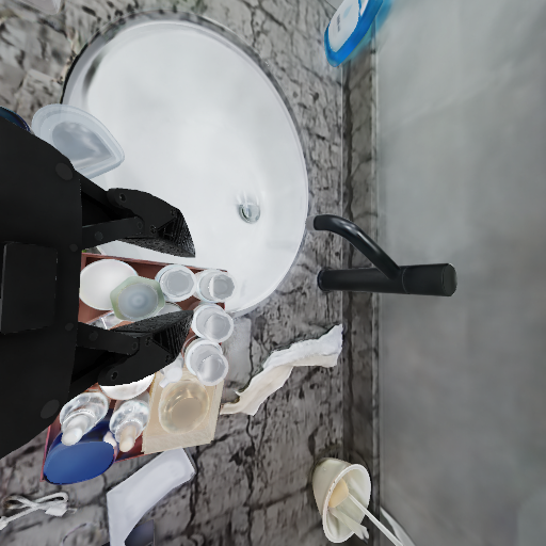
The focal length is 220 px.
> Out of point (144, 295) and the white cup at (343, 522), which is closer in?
Point (144, 295), I think.
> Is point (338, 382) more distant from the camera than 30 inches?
No.
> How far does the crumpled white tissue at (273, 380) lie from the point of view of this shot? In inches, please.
Approximately 13.7 inches.
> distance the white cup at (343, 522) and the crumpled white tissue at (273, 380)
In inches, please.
Close to 10.0 inches.
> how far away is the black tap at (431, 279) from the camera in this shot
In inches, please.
Somewhere near 9.8 inches.
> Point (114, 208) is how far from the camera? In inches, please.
Point (114, 208) sits about 4.0 inches away.
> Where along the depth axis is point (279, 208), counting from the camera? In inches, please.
Depth: 20.0 inches.
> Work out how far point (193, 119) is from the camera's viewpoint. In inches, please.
Depth: 17.6 inches.
